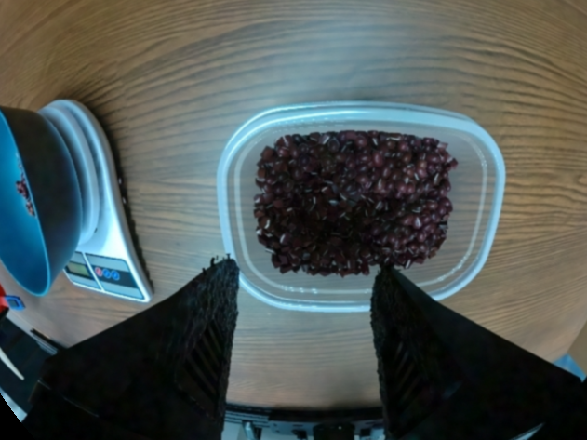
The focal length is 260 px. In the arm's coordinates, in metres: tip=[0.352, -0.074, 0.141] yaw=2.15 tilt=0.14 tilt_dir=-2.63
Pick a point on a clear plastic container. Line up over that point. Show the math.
Clear plastic container: pixel (237, 162)
Going straight down, the gripper lands at: (310, 202)
Gap right in the picture ≈ -0.036 m
Gap up in the picture ≈ 0.036 m
Picture right, in the arm's axes = (cos(yaw), sin(yaw)) = (cos(2.15), sin(2.15)) = (-0.547, 0.837)
Picture up, in the arm's axes = (-sin(yaw), cos(yaw)) = (-0.837, -0.547)
Move = gap right * picture right + gap up * picture up = -0.036 * (-0.547, 0.837) + 0.036 * (-0.837, -0.547) = (-0.010, -0.050) m
Target = tip + move = (0.352, -0.074) + (-0.010, -0.050) = (0.342, -0.124) m
Length of the move = sqrt((-0.010)^2 + (-0.050)^2) = 0.051 m
Already lined up (within 0.02 m)? 0.051 >= 0.02, so no
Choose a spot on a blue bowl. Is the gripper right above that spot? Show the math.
Blue bowl: pixel (50, 167)
Going straight down, the gripper lands at: (310, 202)
Gap right in the picture ≈ -0.183 m
Gap up in the picture ≈ 0.040 m
Picture right, in the arm's axes = (cos(yaw), sin(yaw)) = (cos(2.15), sin(2.15)) = (-0.547, 0.837)
Picture up, in the arm's axes = (-sin(yaw), cos(yaw)) = (-0.837, -0.547)
Move = gap right * picture right + gap up * picture up = -0.183 * (-0.547, 0.837) + 0.040 * (-0.837, -0.547) = (0.067, -0.175) m
Target = tip + move = (0.352, -0.074) + (0.067, -0.175) = (0.419, -0.249) m
Length of the move = sqrt(0.067^2 + (-0.175)^2) = 0.187 m
Lined up (within 0.02 m)? 0.187 >= 0.02, so no
